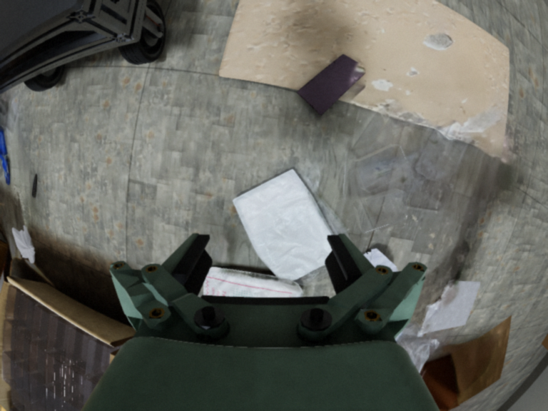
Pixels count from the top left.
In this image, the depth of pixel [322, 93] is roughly 463 millimeters.
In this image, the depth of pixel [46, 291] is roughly 510 millimeters.
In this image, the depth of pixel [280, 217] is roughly 531 millimeters.
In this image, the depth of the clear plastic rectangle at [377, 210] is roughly 508 millimeters.
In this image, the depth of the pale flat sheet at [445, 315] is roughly 628 millimeters.
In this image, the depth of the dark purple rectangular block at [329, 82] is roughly 456 millimeters.
